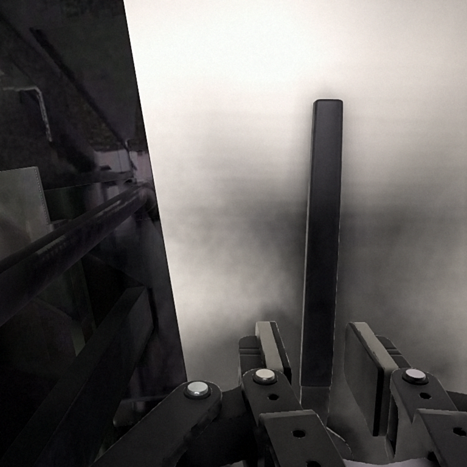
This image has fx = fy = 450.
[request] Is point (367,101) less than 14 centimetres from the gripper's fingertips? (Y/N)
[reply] Y
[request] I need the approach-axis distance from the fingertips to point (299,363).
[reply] 2.1 centimetres
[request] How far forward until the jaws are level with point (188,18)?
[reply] 2.1 centimetres
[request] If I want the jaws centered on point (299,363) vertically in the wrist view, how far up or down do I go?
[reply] 1.8 centimetres down
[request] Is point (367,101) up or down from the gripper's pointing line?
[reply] up
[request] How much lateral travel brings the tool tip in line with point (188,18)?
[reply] 4.4 centimetres left
